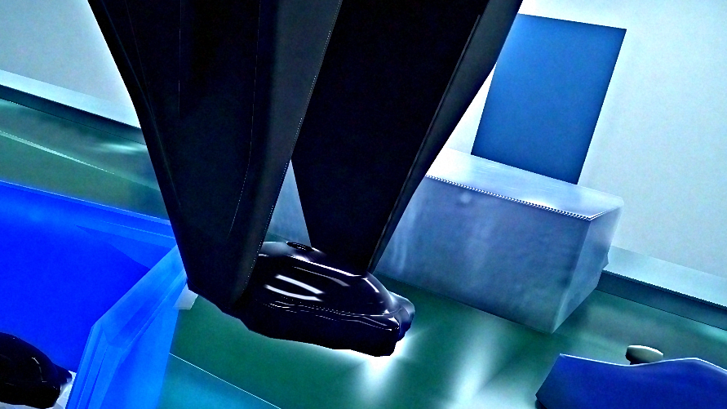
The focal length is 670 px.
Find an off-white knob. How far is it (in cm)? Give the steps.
Pixel: (644, 357)
Endpoints: (625, 355), (662, 355)
Apparent size = 662 − 625 = 37 px
Actual size ≈ 2.6 cm
Depth = focal length × actual size ÷ apparent size = 670 × 2.6 ÷ 37 = 47.1 cm
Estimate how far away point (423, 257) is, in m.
0.604
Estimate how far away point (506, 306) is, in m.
0.572
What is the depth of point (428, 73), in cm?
15.3
